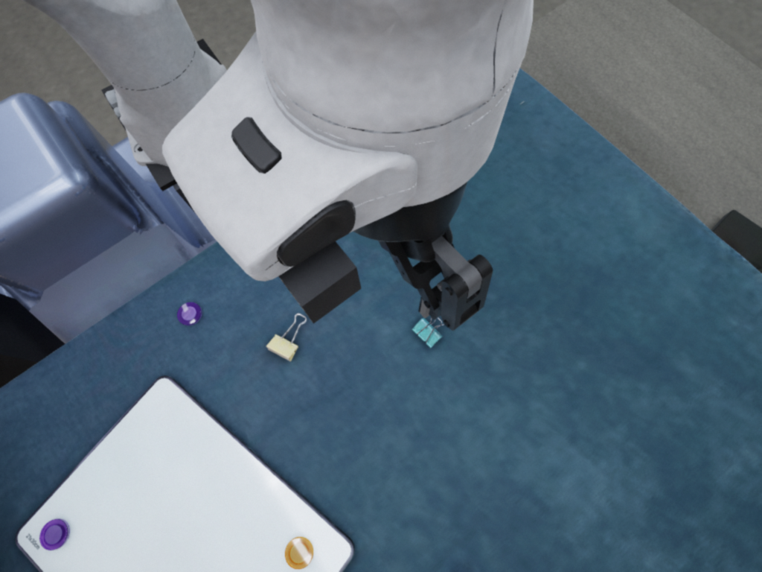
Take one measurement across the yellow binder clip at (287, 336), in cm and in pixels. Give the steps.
True size ≈ 5.8 cm
Opposite edges: (278, 354), (300, 313)
Size in pixels = √((300 − 278)² + (354 − 313)²) = 47 px
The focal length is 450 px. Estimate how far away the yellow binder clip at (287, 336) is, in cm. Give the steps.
Distance from the camera = focal length × true size ÷ size in pixels = 450 × 5.8 ÷ 47 = 55.5 cm
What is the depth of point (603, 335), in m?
0.546
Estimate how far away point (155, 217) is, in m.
0.761
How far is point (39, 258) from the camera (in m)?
0.649
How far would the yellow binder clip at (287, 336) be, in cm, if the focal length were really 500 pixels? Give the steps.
Distance from the camera = focal length × true size ÷ size in pixels = 500 × 5.8 ÷ 47 = 61.7 cm
